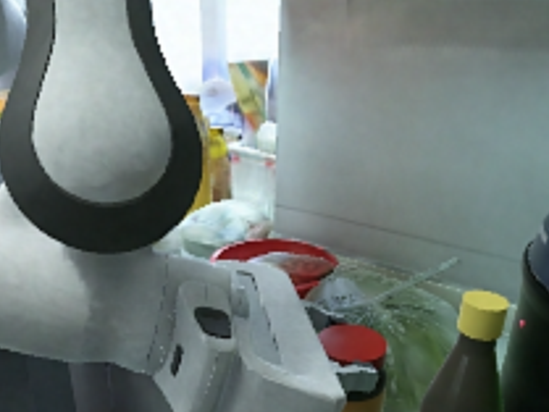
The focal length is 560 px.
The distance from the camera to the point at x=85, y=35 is 28.9 centimetres.
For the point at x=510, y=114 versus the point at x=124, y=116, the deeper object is the point at x=510, y=114.
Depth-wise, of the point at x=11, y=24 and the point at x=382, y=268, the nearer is the point at x=11, y=24.
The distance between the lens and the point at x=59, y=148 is 27.0 centimetres.
